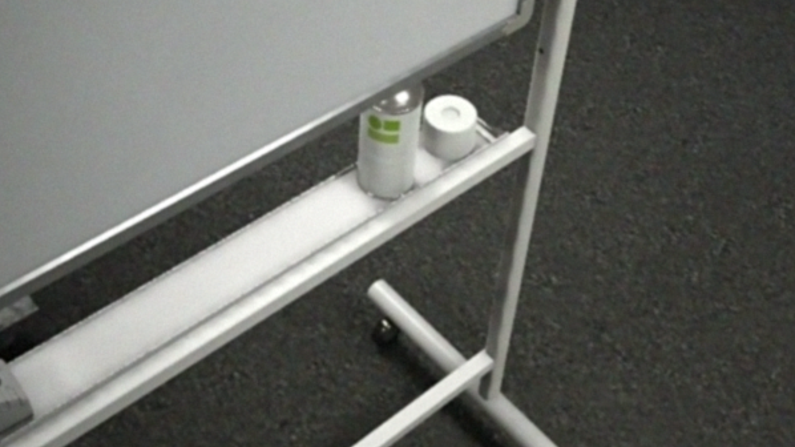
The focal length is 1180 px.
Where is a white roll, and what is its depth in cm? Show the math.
Location: (450, 141)
Edges: (449, 96), (449, 159)
Apparent size = 159 - 96 = 63 px
Real size ≈ 7.4 cm
Depth = focal length × real size / apparent size = 1180 × 7.4 / 63 = 138.6 cm
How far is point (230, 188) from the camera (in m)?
2.19
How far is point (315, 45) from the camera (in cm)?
100.8
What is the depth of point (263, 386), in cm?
191.5
